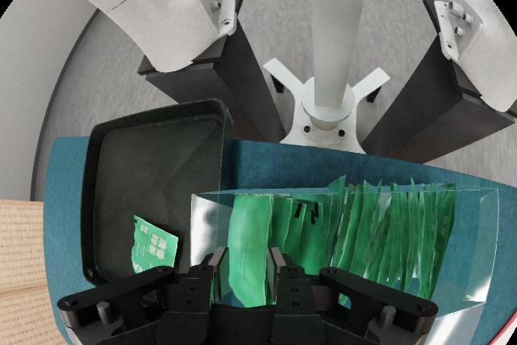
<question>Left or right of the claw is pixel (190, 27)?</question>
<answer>left</answer>
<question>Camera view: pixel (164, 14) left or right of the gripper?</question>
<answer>left</answer>
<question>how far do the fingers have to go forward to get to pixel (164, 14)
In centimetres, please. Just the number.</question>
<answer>4.7</answer>
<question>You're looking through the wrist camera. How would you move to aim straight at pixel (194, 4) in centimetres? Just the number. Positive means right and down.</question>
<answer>-7.0, -27.8</answer>
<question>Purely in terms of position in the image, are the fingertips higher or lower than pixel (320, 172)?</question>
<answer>lower</answer>
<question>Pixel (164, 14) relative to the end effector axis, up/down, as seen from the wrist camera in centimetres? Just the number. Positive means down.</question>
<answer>-25.9</answer>
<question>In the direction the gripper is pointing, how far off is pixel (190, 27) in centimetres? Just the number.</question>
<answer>8.2</answer>
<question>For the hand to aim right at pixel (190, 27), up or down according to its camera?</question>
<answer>up</answer>
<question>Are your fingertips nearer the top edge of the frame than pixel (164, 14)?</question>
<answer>no</answer>
